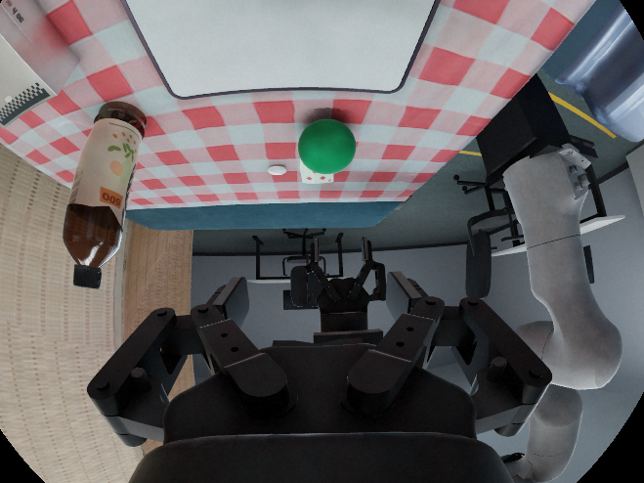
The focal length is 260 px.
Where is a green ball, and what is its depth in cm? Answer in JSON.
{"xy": [316, 146], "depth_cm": 25.0}
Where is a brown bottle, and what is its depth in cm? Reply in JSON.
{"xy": [119, 149], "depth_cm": 19.7}
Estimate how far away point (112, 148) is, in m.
0.191
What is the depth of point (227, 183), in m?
0.427
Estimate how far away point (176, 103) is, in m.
0.227
